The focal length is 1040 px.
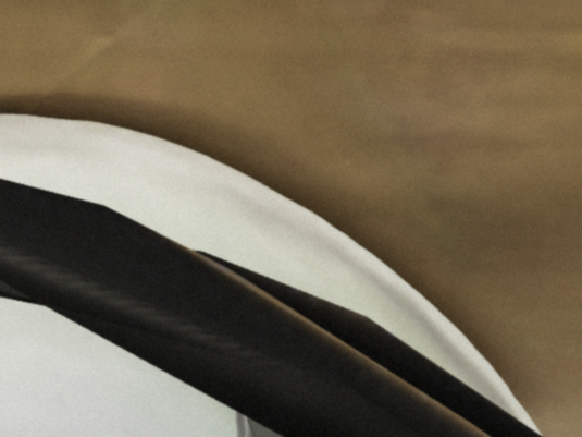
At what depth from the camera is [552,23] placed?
0.625ft

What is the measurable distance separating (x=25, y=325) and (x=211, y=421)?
36mm

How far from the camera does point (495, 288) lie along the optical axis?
0.188 meters

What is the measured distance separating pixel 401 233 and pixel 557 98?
0.037 metres

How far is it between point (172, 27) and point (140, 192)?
37 mm

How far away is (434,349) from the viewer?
6.48 inches

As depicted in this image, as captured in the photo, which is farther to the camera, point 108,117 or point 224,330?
point 108,117

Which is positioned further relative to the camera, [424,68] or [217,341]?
[424,68]

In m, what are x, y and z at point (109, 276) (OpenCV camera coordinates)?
(-0.007, 0.002, 0.042)

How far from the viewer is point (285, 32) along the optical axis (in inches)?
7.27

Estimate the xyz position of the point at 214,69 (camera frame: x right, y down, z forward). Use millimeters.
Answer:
(-13, -26, 183)

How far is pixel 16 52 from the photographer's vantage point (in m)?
0.179

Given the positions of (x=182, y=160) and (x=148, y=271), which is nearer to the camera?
(x=148, y=271)

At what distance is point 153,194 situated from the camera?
15.9 cm

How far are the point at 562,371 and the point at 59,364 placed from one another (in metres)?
0.088

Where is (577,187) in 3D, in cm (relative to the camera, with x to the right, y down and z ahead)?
(5.1, -0.5, 19.0)

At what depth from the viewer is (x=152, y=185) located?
0.523 ft

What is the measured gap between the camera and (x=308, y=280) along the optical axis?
163 mm

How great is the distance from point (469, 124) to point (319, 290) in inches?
1.81

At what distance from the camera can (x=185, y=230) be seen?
16.1cm

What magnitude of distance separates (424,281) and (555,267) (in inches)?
0.93

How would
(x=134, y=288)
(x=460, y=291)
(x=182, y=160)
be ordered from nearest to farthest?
(x=134, y=288), (x=182, y=160), (x=460, y=291)

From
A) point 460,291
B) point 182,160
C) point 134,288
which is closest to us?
point 134,288
